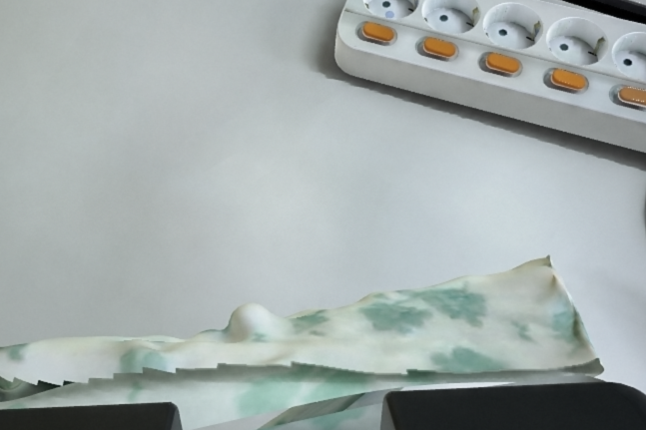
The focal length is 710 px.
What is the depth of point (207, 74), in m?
0.512
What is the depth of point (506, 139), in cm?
48.5
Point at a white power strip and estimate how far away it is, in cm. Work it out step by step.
Pixel: (528, 68)
Opposite edges: (562, 130), (589, 12)
Apparent size = √((589 − 562)² + (130 − 12)²) = 121 px
Actual size ≈ 8.1 cm
Distance from the camera = focal length × actual size / apparent size = 710 × 8.1 / 121 = 47.5 cm
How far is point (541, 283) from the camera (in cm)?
15.9
